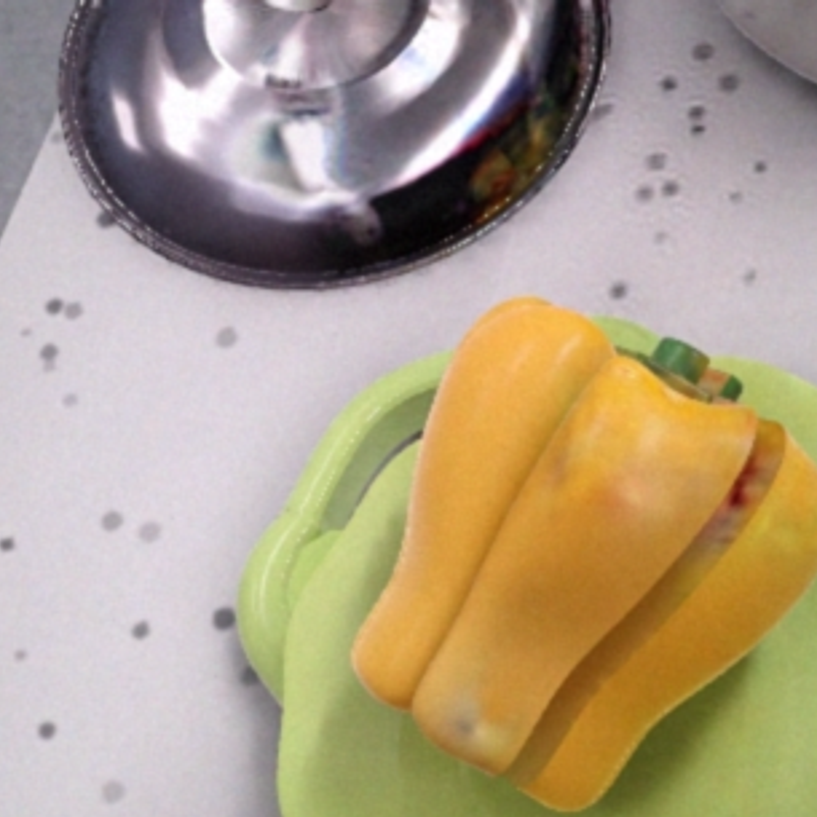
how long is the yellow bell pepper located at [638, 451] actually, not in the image 48 millimetres
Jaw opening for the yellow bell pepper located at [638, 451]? 31 millimetres
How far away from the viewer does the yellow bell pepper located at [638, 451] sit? 170 millimetres
